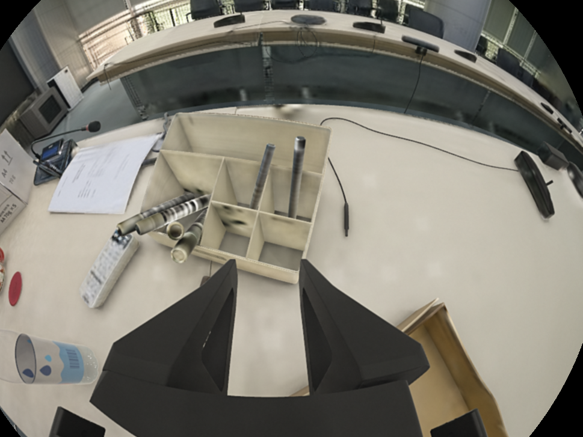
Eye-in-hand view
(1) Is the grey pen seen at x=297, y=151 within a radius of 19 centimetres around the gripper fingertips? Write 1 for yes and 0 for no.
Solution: 1
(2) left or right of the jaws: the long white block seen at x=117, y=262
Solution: left
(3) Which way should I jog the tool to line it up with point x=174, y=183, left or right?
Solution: left
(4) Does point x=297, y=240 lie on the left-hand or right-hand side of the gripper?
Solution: right
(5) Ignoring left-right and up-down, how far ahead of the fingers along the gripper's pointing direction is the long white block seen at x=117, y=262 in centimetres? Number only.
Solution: 12.5
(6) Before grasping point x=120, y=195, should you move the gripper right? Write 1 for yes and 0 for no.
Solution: 0
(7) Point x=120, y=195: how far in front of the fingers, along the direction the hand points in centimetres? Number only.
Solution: 25.6
